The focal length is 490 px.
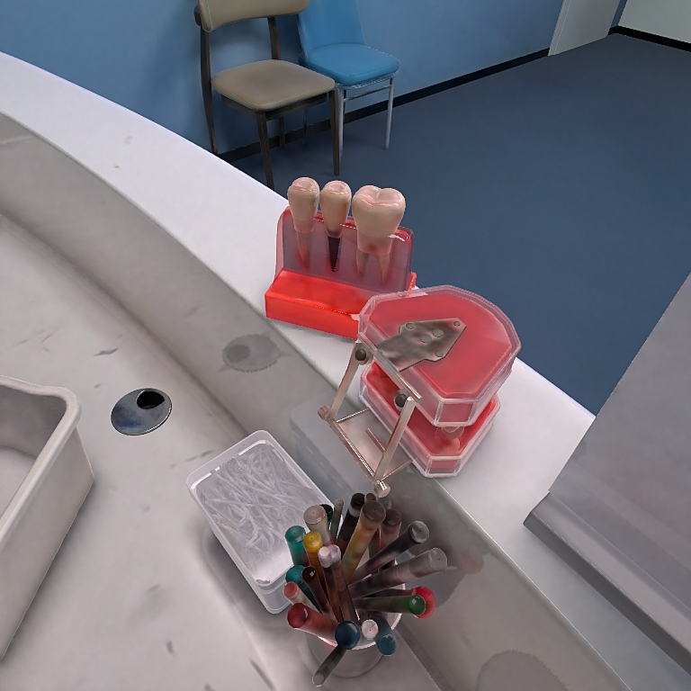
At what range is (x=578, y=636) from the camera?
0.206m

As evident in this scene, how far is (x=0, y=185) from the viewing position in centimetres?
69.3

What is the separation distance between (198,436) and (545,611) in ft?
1.196

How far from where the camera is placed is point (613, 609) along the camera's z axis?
213 millimetres

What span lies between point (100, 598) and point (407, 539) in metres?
0.275

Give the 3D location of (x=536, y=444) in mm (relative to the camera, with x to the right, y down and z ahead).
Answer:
(104, 54, 269)

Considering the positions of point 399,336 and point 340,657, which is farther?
point 340,657

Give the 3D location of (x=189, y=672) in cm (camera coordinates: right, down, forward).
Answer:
(-11.2, 23.5, 35.6)

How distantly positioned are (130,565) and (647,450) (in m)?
0.392

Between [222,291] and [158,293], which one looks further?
[158,293]

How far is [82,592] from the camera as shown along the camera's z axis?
39.1 cm

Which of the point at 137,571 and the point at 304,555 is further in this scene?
the point at 137,571

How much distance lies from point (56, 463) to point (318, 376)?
9.03 inches

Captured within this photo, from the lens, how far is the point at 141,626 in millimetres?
375

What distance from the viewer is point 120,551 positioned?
16.27 inches

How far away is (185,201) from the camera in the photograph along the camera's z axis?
1.416 feet

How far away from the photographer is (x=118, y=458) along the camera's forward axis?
47.4cm

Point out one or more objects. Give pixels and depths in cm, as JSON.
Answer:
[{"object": "marker", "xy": [315, 520], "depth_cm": 27.8}, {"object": "tooth model", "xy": [370, 257], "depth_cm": 29.3}, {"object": "beige chair", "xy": [265, 103], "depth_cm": 194.7}]
